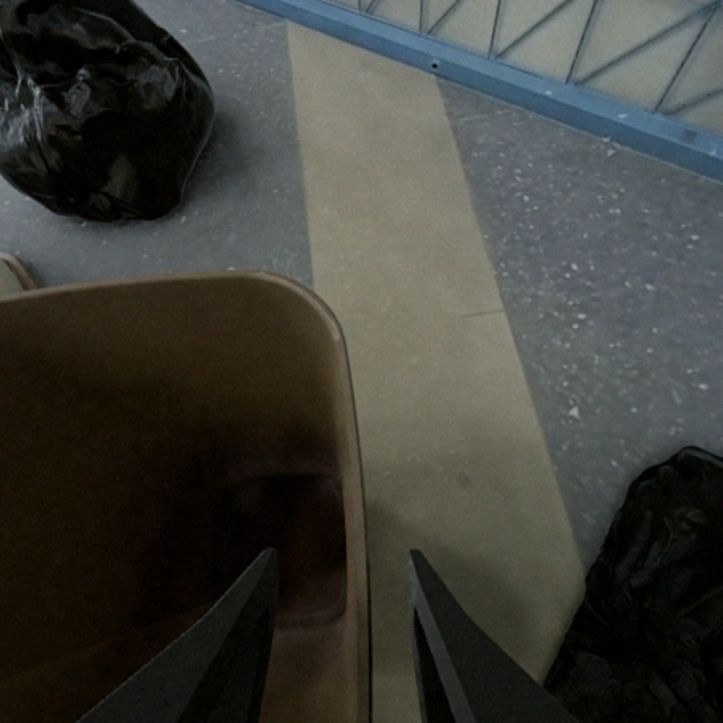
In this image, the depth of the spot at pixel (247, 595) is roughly 84 millimetres.
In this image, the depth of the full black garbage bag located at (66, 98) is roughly 455 millimetres.
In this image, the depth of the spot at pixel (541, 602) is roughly 316 millimetres.
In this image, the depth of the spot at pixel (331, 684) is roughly 181 millimetres.
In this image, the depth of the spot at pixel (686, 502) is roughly 290 millimetres.
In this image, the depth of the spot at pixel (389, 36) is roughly 628 millimetres.
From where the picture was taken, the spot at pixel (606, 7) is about 478 millimetres away.
